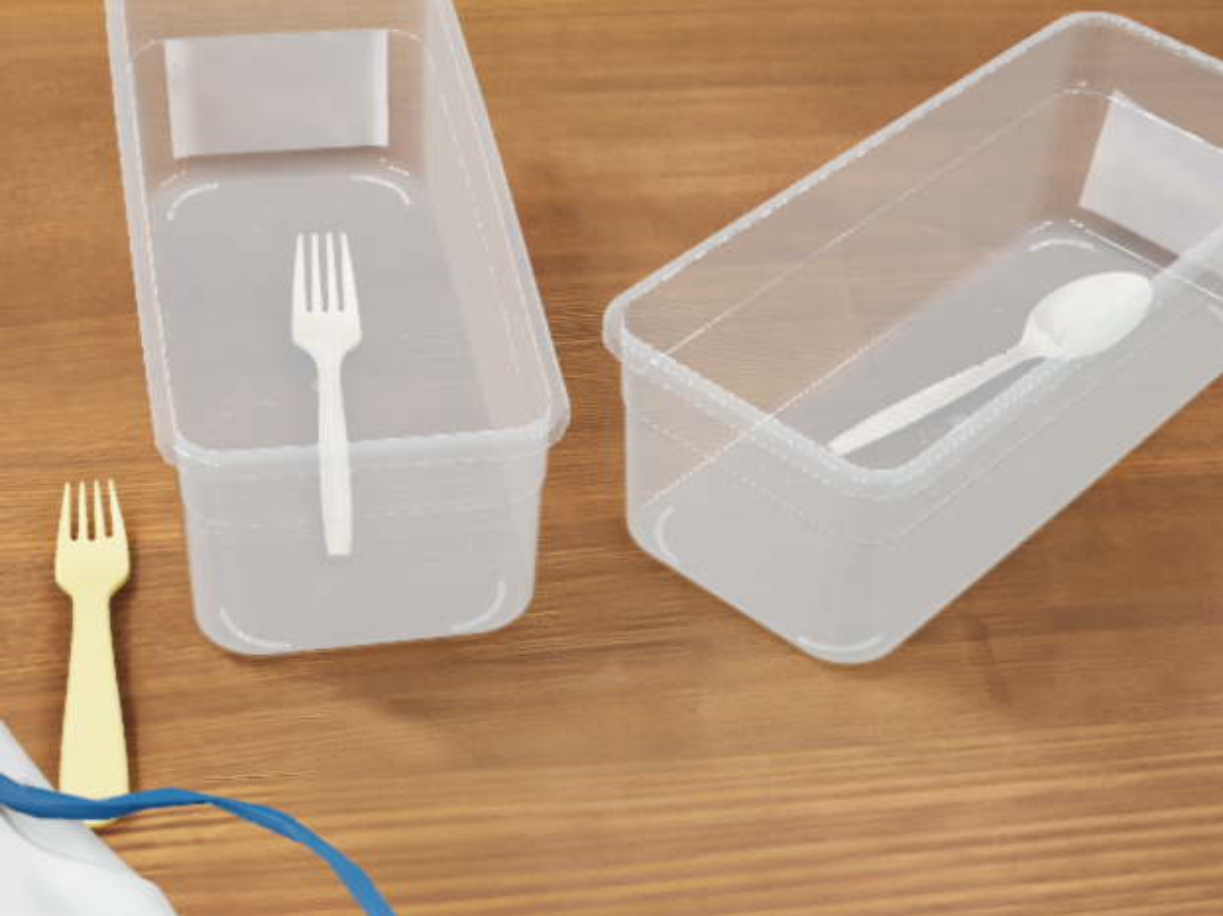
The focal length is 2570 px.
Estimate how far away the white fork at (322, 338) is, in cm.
100.6
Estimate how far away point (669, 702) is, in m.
0.88
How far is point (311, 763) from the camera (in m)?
0.84
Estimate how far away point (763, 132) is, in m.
1.15
